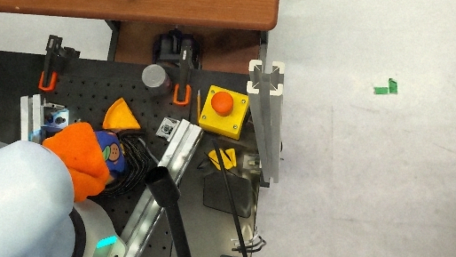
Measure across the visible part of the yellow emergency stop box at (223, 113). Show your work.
True span ≈ 8.4 cm
Edges: (217, 135), (231, 91)
Span in pixels = √((231 − 217)² + (135 − 91)²) = 46 px
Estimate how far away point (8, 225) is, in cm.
49.1
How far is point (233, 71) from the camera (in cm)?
166.1
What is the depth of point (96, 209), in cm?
84.2
